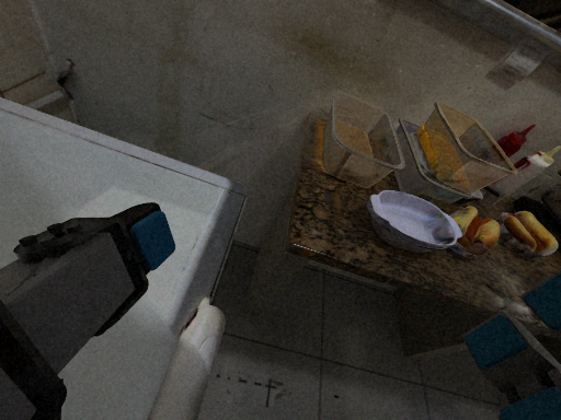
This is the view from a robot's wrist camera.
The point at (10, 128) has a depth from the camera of 43.0 centimeters.
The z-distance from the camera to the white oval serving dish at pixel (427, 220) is 62.6 centimeters.
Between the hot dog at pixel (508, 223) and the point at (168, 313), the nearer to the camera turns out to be the point at (168, 313).
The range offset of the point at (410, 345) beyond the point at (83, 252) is 128.8 centimeters.
